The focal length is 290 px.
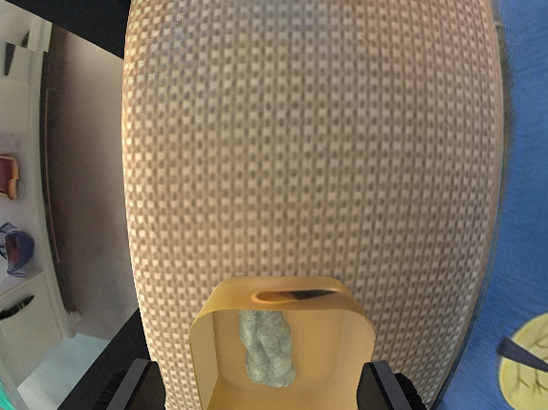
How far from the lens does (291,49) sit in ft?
0.914

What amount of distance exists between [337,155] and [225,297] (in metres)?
0.185

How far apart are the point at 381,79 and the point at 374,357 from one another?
1.186ft

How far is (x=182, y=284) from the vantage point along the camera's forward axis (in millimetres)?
329

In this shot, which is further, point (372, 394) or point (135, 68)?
point (135, 68)

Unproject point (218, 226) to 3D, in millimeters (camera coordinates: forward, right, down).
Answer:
(317, -61, 24)

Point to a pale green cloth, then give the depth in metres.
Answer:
(266,325), 0.301 metres

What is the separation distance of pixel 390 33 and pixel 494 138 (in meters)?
0.188

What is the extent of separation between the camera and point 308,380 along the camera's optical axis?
0.352 meters

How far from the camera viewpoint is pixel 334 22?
271 mm

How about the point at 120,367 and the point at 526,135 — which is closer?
the point at 526,135

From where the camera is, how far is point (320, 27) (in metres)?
0.273

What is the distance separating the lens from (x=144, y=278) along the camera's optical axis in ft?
1.076

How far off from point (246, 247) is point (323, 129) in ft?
0.507

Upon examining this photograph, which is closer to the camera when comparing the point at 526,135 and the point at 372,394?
the point at 372,394

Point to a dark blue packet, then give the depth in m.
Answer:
(17, 244), 0.598 m

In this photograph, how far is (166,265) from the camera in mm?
323

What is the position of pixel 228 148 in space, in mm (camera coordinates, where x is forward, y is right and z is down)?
(298, -48, -59)

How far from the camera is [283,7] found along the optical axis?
0.880 feet
